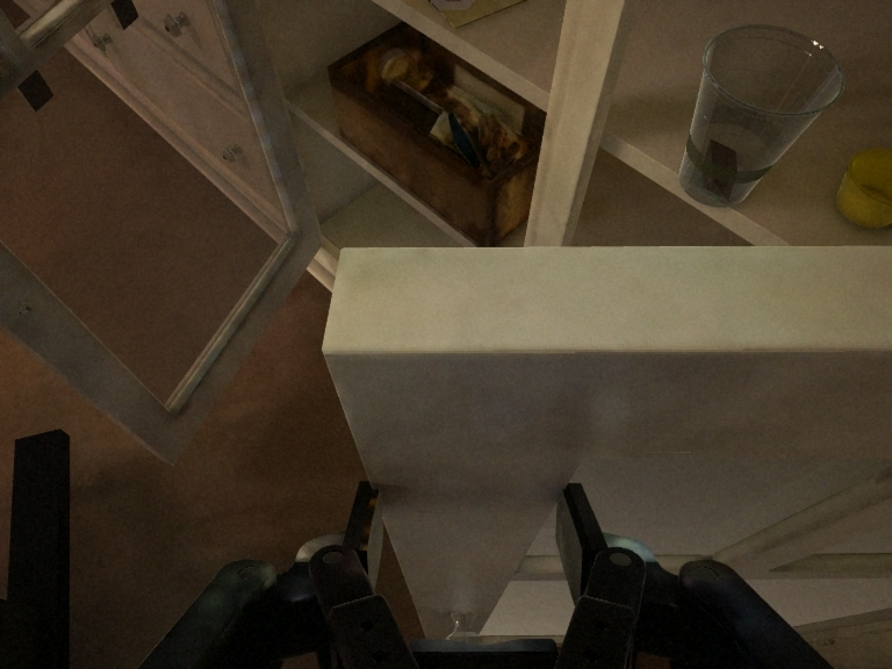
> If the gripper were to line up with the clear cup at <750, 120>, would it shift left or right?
right
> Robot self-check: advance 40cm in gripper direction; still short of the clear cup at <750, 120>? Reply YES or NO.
NO
